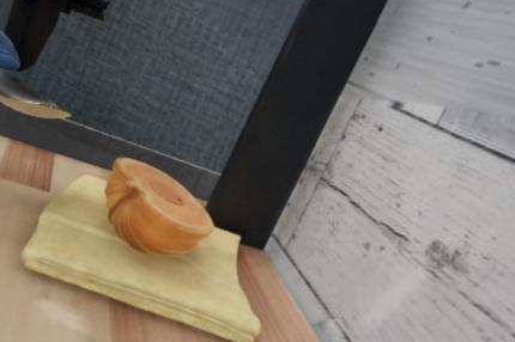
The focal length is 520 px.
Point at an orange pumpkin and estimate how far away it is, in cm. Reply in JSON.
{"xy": [141, 201], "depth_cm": 22.8}
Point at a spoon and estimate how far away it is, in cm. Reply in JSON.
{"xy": [2, 75], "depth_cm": 22.3}
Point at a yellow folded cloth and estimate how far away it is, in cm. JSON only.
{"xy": [68, 256], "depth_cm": 21.3}
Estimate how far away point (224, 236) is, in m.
0.31
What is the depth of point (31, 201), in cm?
26.5
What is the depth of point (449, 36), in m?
0.25
